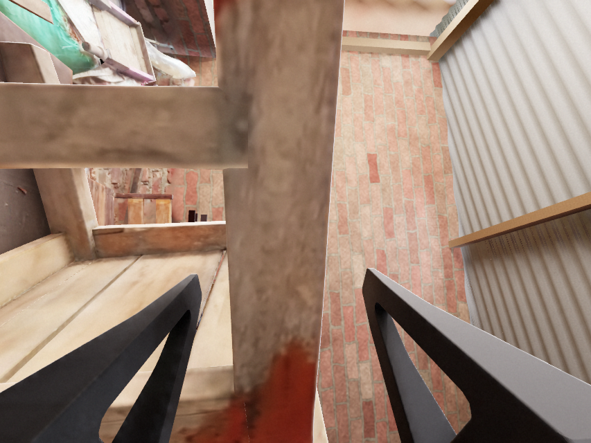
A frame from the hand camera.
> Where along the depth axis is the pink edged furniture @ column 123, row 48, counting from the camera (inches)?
52.8 in
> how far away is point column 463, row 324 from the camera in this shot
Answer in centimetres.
6.6 cm
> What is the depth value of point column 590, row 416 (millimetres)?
41 mm
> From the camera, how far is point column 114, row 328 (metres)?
0.066 m
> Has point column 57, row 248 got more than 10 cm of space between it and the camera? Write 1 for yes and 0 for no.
1
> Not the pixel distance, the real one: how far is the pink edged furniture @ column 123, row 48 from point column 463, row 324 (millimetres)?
1880 mm
